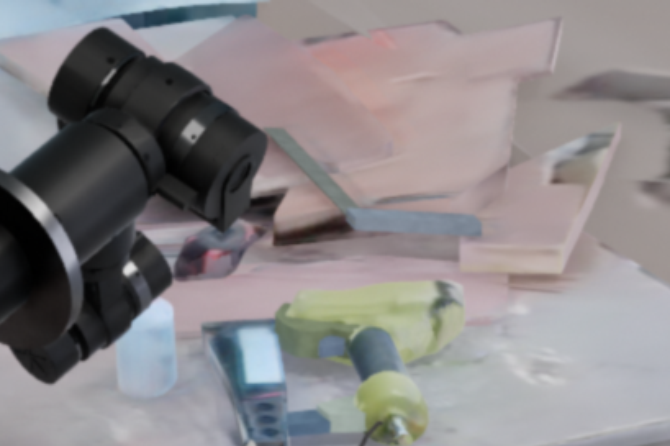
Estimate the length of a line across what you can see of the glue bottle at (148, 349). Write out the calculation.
Physical size: about 5.6 cm
Opposite edges: (116, 351), (174, 348)
Apparent size = sqrt((174 - 116)^2 + (351 - 348)^2) = 58 px
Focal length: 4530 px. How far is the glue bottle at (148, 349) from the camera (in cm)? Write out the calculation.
Distance = focal length * physical size / apparent size = 4530 * 5.6 / 58 = 437.4 cm
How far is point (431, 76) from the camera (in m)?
5.014
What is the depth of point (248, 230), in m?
4.612
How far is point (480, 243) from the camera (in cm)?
463.0
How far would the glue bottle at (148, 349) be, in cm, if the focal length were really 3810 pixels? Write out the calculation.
Distance = focal length * physical size / apparent size = 3810 * 5.6 / 58 = 367.9 cm
